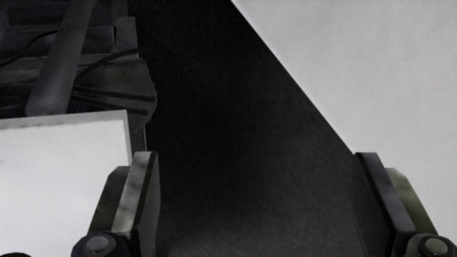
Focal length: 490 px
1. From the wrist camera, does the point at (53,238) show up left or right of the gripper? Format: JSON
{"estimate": "left"}
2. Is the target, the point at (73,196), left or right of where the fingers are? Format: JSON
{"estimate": "left"}
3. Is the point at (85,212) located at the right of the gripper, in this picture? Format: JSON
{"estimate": false}
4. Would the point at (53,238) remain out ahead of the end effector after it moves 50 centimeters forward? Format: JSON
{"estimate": false}
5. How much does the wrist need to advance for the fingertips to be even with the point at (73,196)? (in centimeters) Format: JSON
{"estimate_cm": 23.0}
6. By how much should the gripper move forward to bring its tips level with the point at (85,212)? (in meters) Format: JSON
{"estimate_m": 0.230}
